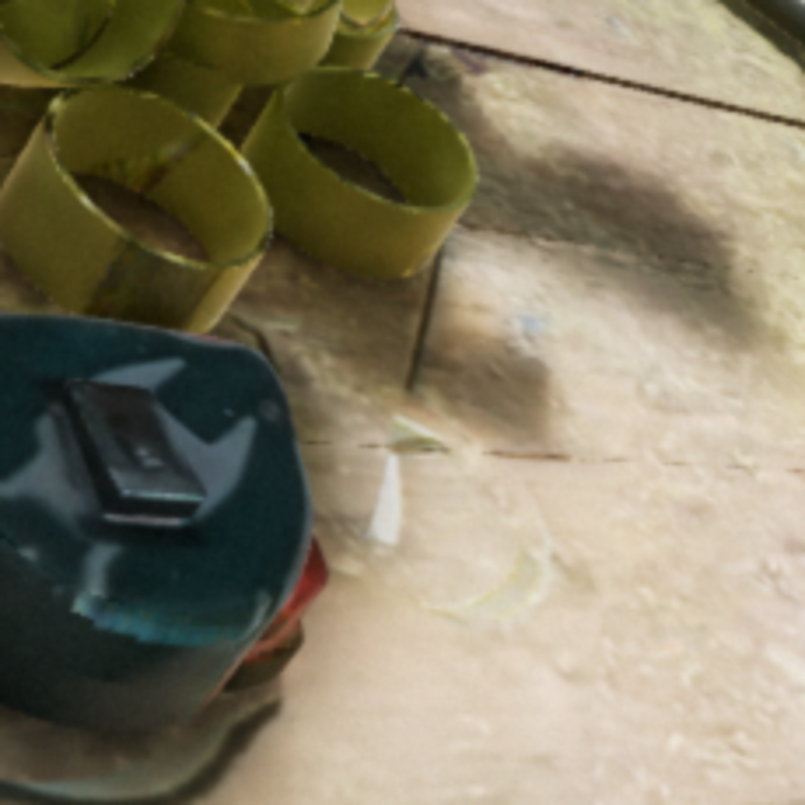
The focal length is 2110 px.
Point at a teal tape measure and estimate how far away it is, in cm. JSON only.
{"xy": [134, 456], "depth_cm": 33.8}
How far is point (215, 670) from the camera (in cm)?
34.1
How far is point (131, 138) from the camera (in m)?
0.447
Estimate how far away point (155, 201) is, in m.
0.456
